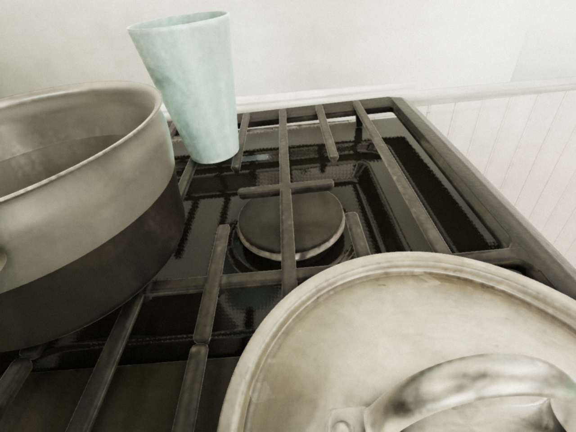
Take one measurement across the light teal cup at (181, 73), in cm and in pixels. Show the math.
True size ≈ 13.1 cm
Opposite edges: (177, 15), (187, 150)
Size in the image = √((187 − 177)² + (150 − 15)²) = 135 px
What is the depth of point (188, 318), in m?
0.26
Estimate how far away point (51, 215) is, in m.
0.13
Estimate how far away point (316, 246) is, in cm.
27.2
